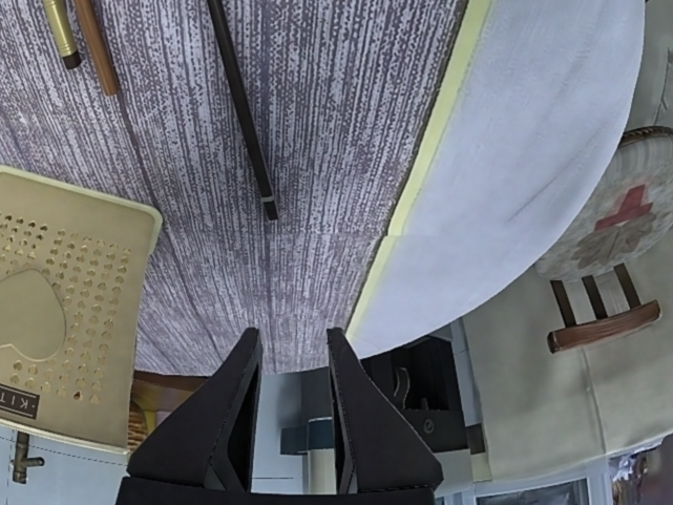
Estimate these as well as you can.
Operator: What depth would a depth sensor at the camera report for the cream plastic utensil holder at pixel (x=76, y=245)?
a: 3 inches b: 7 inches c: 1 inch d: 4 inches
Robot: b
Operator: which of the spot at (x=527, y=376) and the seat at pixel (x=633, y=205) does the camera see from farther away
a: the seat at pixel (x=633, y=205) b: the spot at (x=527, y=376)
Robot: b
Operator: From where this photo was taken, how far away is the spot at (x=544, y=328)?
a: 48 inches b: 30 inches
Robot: b
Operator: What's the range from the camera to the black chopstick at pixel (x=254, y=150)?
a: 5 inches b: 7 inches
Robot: b
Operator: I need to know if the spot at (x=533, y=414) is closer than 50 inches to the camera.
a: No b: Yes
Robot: b
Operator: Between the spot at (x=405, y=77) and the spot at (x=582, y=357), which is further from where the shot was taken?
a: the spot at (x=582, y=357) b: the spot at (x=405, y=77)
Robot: a
